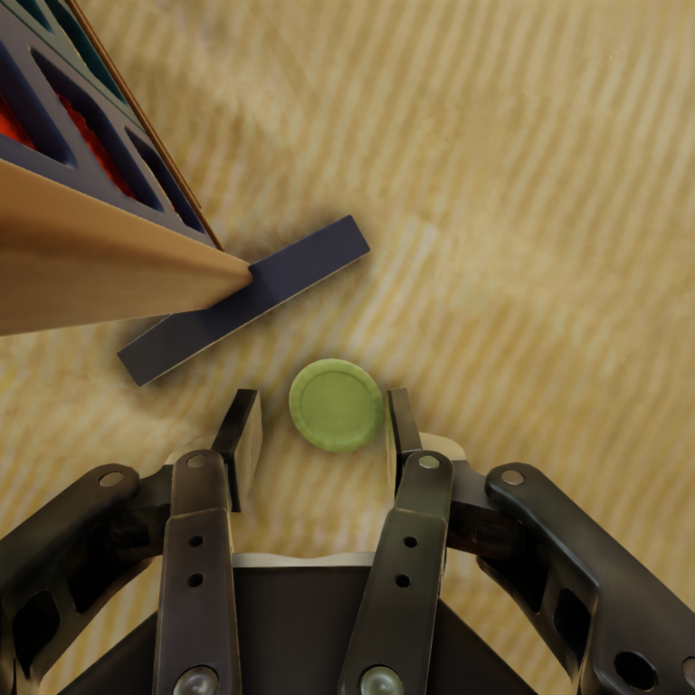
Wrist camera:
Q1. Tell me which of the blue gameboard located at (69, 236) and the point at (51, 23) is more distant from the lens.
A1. the point at (51, 23)

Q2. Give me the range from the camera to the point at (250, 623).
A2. about 8 centimetres

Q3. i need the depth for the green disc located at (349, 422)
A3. about 17 centimetres

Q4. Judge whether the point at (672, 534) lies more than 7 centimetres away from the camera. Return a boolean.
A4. true

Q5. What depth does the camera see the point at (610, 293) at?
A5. about 16 centimetres

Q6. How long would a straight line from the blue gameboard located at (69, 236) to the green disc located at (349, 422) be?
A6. about 13 centimetres

